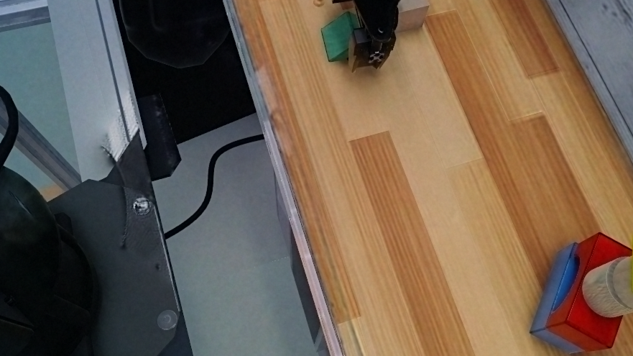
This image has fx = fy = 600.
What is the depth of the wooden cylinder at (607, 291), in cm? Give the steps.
Actual size: about 3.0 cm
Edge pixels: (603, 264), (612, 317)
Size in pixels = sqrt((612 - 603)^2 + (317 - 264)^2) = 54 px
Depth = focal length * actual size / size in pixels = 600 * 3.0 / 54 = 33.3 cm
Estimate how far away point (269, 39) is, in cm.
44.9
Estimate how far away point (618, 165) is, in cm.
44.0
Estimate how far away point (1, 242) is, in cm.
25.8
